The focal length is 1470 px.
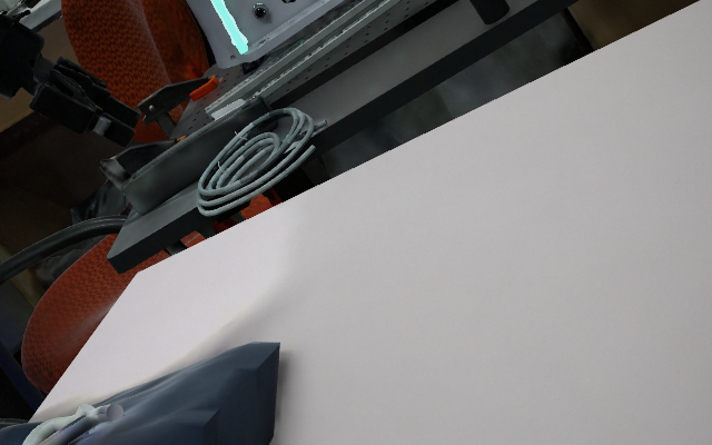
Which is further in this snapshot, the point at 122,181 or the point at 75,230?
the point at 75,230

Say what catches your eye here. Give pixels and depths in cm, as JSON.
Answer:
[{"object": "coiled cord", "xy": [213, 168], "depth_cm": 146.5}]

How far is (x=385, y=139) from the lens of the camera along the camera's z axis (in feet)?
9.783

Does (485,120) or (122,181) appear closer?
(485,120)

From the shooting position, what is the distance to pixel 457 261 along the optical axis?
2.682 feet

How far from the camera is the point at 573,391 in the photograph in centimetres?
62.6

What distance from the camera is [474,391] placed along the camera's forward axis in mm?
679

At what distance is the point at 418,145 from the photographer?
1033mm

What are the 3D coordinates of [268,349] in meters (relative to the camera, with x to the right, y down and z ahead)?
(-0.049, 0.072, 0.826)

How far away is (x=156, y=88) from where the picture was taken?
2.496 metres

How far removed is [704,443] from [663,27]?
0.451m

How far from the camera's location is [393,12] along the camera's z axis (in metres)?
1.580

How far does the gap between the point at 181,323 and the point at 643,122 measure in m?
0.364

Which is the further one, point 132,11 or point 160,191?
point 132,11

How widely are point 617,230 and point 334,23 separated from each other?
0.908 metres

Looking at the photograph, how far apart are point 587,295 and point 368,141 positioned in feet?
7.580

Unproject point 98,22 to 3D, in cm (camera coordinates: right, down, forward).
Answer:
(-44.4, -34.4, 253.1)

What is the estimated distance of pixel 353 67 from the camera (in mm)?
1540
